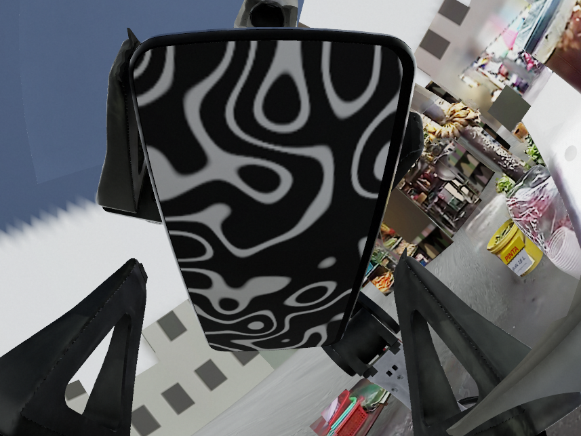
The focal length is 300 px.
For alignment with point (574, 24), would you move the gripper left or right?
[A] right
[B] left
A
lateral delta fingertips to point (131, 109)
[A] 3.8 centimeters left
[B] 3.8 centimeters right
A
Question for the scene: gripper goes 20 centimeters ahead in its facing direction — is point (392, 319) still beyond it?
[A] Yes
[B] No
B
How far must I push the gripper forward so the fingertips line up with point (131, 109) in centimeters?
1.0 centimeters
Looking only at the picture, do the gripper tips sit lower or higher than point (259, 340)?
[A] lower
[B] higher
B
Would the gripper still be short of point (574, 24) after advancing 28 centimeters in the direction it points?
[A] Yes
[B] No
B
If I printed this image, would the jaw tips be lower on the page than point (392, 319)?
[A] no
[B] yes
A
